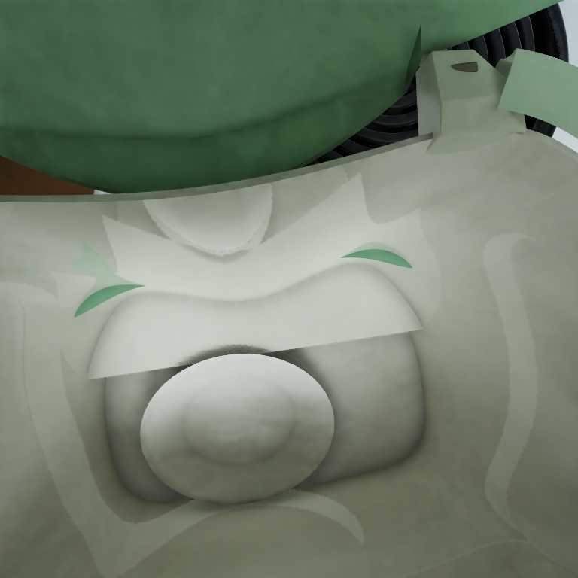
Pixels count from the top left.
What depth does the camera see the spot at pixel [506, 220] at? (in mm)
188 millimetres
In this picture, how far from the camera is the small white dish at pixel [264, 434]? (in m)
0.343 metres
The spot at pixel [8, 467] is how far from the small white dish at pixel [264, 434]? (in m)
0.151 metres
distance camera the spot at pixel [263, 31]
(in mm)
118 millimetres
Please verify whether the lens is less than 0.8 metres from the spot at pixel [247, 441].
yes
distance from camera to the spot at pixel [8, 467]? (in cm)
24.4 centimetres
